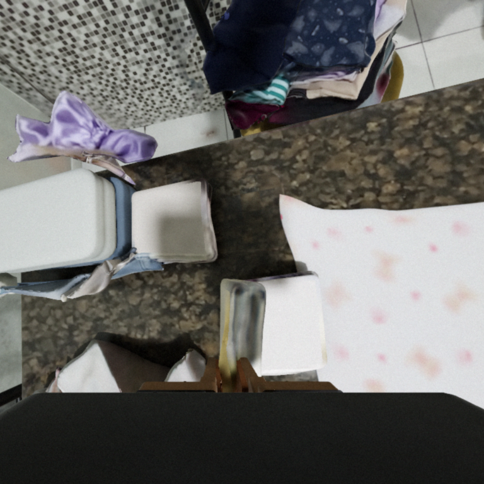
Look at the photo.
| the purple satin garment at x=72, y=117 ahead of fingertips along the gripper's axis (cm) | 7.8 |
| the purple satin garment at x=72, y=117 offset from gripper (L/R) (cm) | left: 15.7 |
